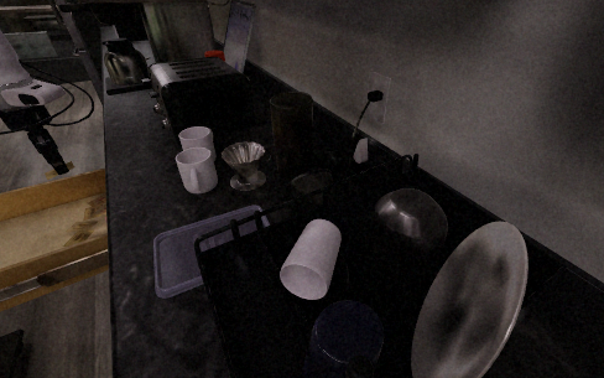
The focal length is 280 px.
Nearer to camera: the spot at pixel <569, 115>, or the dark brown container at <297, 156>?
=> The spot at pixel <569, 115>
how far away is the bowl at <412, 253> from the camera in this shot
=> 16.2 inches
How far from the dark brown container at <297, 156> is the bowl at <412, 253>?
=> 14.9 inches
